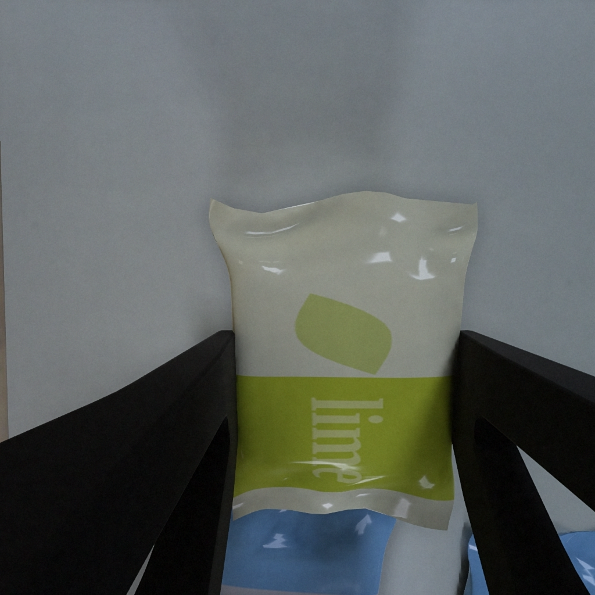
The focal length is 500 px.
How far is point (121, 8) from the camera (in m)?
0.107
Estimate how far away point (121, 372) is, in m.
0.127
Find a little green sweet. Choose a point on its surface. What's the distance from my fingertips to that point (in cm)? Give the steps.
Where the fingertips would meet: at (343, 362), depth ~ 8.5 cm
Little green sweet: at (306, 306), depth ~ 7.6 cm
Forward = object depth - fingertip depth = 7.6 - 8.5 = -0.9 cm
Right of the fingertips ~ -0.6 cm
Down from the fingertips ~ -1.0 cm
Straight-line distance = sqrt(forward**2 + right**2 + down**2) = sqrt((-0.9)**2 + (-0.6)**2 + (-1.0)**2) = 1.5 cm
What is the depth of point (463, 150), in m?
0.114
